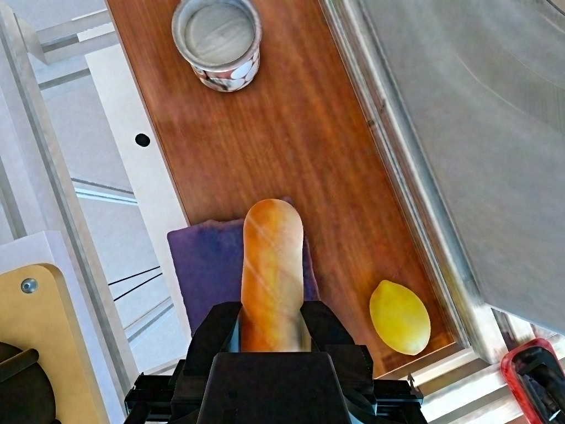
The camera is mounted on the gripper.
estimated 3D distance, the yellow lemon @ (409, 329) to point (213, 165) = 0.19 m.
point (213, 165) camera range = 0.21 m.
measured depth of the bread @ (266, 318) = 0.11 m.
the yellow lemon @ (409, 329) distance from lens = 0.17 m.
estimated depth of point (552, 326) = 0.13 m.
